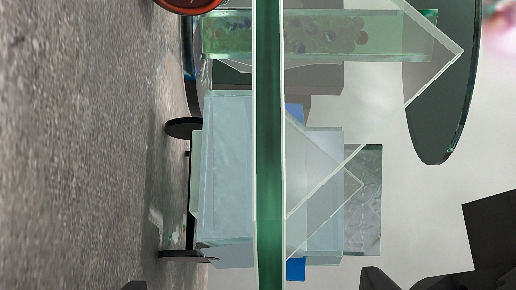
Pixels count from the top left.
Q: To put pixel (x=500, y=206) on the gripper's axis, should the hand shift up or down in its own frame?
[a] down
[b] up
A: a
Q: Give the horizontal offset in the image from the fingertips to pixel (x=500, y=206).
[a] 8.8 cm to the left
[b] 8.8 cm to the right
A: b
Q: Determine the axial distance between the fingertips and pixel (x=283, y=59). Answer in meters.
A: 0.019 m
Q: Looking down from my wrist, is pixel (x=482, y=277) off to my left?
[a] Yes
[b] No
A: b
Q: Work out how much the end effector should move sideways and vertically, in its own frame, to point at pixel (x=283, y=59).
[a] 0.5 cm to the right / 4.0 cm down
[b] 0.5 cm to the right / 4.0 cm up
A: b
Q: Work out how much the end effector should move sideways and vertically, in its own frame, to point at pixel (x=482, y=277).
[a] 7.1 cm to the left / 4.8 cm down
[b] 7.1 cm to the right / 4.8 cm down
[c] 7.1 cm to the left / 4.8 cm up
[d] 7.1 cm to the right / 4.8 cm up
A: b
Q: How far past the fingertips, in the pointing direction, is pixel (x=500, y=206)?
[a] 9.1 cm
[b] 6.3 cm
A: a
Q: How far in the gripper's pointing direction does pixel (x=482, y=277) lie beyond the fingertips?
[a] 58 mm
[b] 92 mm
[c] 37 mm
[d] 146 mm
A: a
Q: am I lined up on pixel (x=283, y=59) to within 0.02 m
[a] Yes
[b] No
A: b
